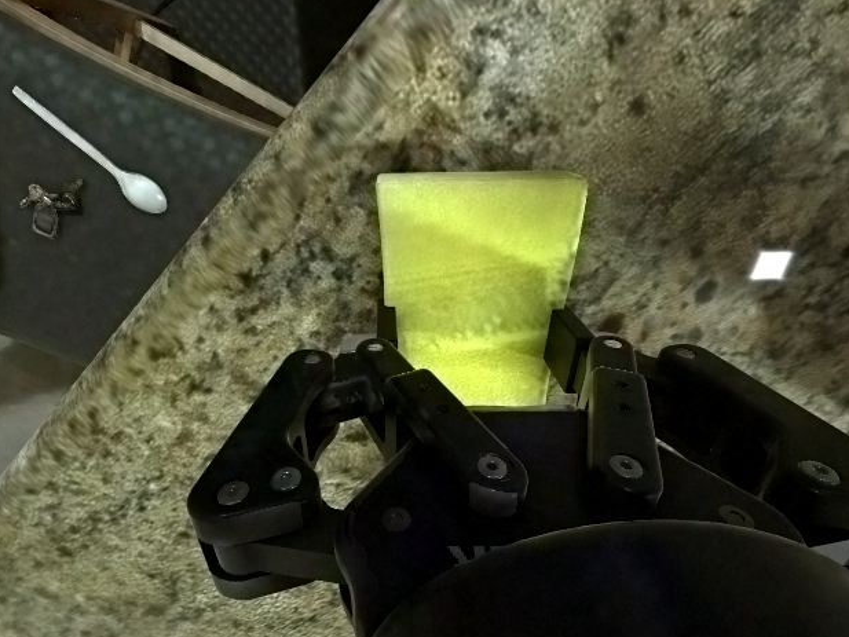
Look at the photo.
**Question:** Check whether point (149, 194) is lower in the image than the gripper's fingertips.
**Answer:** No

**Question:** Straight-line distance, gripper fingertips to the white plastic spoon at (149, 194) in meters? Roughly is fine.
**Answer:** About 0.44 m

